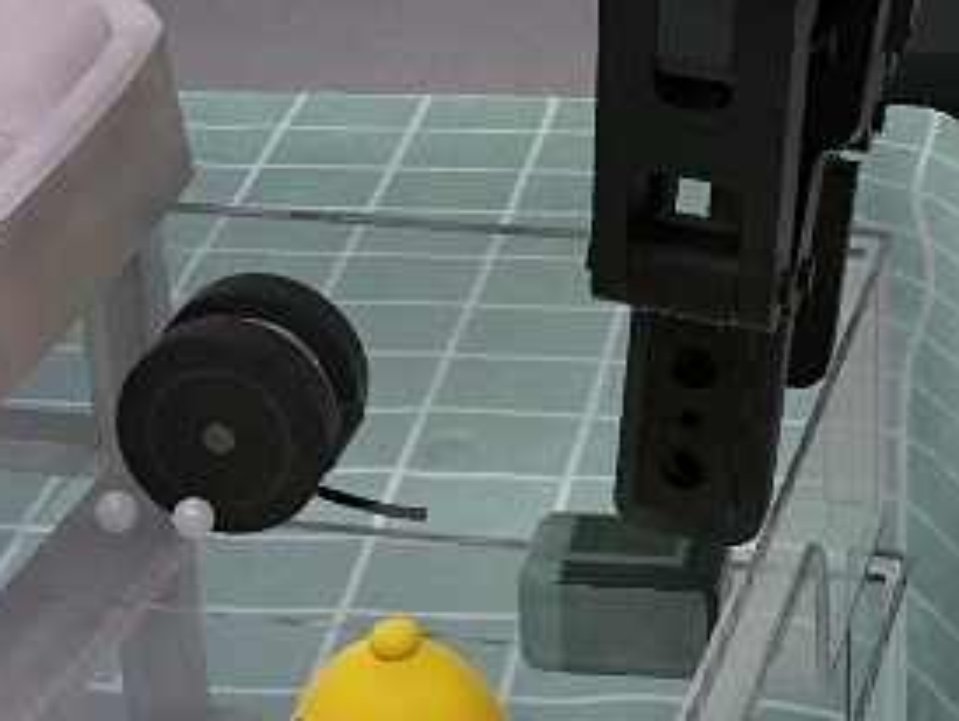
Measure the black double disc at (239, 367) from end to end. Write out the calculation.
Real size: about 4.5 cm
Edges: (232, 276), (253, 531)
Size in the image = sqrt((253 - 232)^2 + (531 - 276)^2) = 256 px
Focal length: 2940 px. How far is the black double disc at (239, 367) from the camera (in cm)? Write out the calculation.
Depth = focal length * real size / size in the image = 2940 * 4.5 / 256 = 51.7 cm
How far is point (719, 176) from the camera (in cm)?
36.5
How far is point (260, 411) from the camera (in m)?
0.50
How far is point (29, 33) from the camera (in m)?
0.52
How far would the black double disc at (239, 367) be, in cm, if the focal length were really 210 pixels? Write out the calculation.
Depth = focal length * real size / size in the image = 210 * 4.5 / 256 = 3.7 cm
